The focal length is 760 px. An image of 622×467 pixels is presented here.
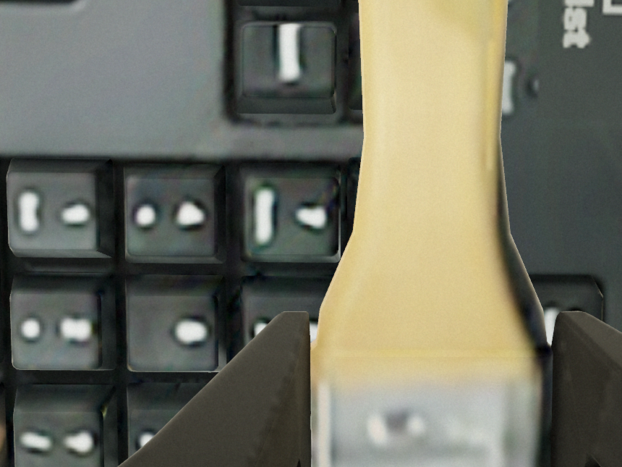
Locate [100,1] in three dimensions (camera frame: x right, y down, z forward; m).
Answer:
(-0.035, -0.039, 0.130)

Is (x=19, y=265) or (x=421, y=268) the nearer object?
(x=421, y=268)

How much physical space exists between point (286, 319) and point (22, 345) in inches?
2.88

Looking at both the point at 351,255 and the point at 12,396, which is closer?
the point at 351,255

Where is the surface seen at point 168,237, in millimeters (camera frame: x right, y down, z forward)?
(-23, 1, 127)

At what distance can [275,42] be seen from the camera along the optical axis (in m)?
0.12

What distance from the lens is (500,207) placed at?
0.08 metres

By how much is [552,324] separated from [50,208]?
85mm

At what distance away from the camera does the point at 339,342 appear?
0.254 ft

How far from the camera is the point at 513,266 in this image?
0.08 metres

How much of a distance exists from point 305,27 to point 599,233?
6.1cm

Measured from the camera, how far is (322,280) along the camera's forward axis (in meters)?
0.13

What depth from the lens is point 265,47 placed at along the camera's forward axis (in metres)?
0.12

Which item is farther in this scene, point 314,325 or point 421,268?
point 314,325

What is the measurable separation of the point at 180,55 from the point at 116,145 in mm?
19

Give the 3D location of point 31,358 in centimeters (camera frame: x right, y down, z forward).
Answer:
(-4.6, 2.1, 13.0)

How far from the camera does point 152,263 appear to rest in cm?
13.5

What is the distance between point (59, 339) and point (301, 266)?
4.2 centimetres

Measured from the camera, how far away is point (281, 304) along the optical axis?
0.416 feet

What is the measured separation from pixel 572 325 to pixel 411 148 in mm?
23

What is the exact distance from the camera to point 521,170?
130mm
